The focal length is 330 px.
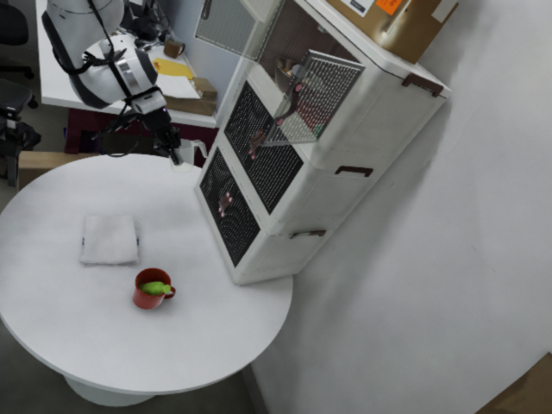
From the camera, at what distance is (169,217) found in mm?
1191

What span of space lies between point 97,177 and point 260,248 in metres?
0.640

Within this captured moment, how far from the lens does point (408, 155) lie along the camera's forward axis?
938 mm

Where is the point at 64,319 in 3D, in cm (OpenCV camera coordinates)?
(-51.0, 27.3, 82.4)

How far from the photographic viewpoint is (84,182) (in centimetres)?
113.5

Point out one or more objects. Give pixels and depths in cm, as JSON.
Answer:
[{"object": "clear jug", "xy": [184, 154], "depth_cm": 99.1}, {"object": "folded towel", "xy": [108, 233], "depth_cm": 101.8}, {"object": "white cabinet", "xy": [254, 213], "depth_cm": 100.5}]

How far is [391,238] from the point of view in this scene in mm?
984

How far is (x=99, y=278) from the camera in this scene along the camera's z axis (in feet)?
3.058

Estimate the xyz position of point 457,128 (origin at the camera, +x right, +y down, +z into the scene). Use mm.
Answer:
(477, -206, 824)

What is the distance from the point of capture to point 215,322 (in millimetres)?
989

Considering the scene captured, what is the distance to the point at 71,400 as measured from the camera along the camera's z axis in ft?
4.342

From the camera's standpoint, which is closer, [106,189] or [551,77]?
[551,77]

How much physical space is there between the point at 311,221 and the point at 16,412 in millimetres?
1276

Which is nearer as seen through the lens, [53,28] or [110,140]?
[53,28]

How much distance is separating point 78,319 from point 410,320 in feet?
2.910

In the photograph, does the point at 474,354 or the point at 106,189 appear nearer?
the point at 474,354

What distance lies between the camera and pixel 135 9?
7.586ft

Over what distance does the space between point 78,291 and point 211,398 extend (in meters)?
0.964
